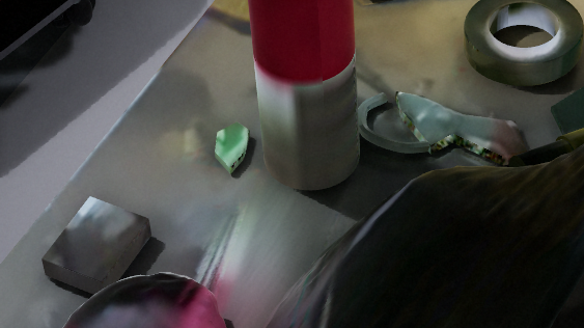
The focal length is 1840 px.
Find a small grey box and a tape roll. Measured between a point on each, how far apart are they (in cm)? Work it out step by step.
Small grey box: at (107, 227), depth ≈ 96.3 cm
Tape roll: at (550, 16), depth ≈ 106.1 cm
Gap across the image ≈ 27.0 cm
Depth gap = 106.1 - 96.3 = 9.8 cm
Straight-line distance = sqrt(gap across the image^2 + depth gap^2) = sqrt(27.0^2 + 9.8^2) = 28.7 cm
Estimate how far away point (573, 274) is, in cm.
69.4
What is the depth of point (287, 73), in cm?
93.1
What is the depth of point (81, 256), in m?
0.95
